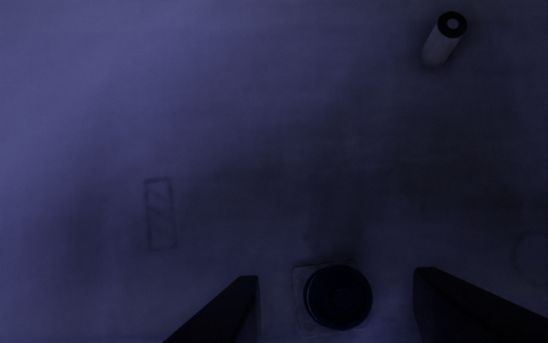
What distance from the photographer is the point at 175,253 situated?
5.29 inches

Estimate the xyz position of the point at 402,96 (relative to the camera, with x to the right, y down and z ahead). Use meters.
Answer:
(0.037, -0.021, 0.144)

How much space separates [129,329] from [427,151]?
0.093 meters

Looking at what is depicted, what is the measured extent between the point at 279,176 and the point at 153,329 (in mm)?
52

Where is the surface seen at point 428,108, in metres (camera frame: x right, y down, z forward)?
(0.044, -0.018, 0.143)

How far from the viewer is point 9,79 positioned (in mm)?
147

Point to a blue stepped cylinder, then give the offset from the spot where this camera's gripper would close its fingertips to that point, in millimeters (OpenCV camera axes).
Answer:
(333, 299), offset (-1, 0, -3)

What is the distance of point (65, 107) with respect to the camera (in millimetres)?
145

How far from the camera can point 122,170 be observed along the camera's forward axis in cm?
14.0

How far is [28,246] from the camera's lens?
0.135 m

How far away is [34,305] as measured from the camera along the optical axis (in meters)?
0.132

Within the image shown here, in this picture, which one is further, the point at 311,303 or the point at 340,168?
the point at 340,168

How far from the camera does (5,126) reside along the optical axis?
0.472ft

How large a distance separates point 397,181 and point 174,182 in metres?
0.062

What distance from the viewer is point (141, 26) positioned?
0.151 metres

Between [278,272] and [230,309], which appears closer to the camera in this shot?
[230,309]

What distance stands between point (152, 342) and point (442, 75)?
0.109 m
